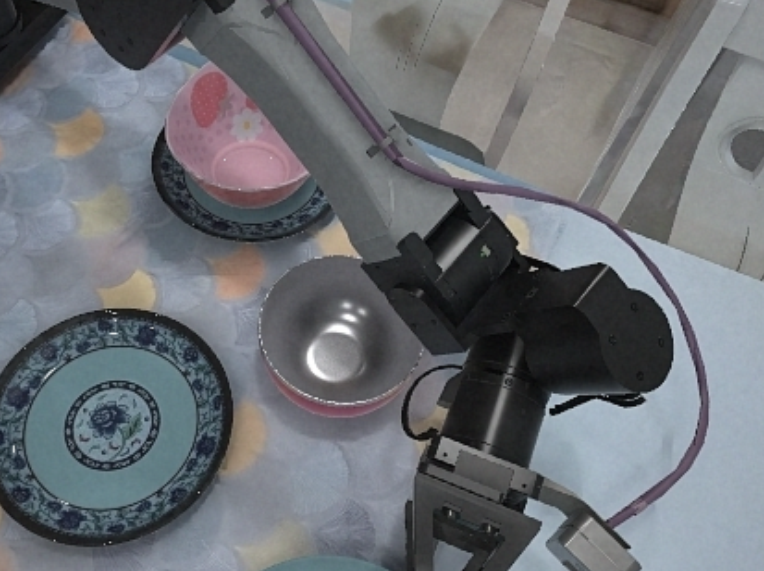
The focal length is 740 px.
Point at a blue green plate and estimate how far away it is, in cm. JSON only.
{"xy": [141, 451], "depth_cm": 54.2}
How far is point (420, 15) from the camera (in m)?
1.032
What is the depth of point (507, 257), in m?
0.468
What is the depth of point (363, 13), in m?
1.065
